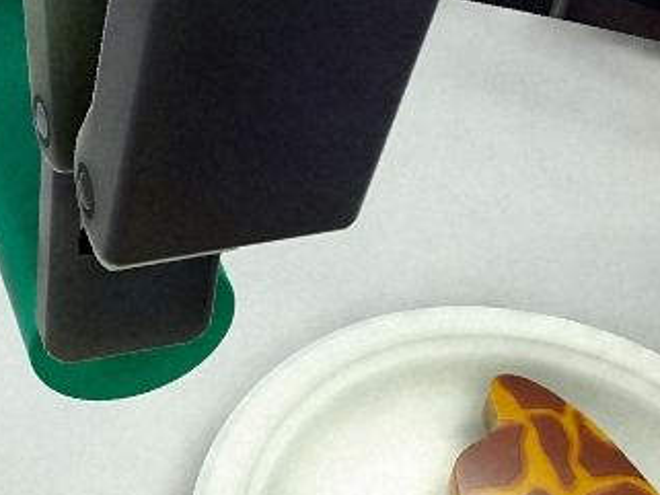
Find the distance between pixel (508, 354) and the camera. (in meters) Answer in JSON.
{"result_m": 0.458}
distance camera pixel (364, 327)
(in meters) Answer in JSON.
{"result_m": 0.452}
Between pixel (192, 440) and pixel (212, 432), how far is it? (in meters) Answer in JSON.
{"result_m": 0.006}
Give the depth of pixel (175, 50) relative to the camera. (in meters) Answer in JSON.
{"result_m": 0.152}
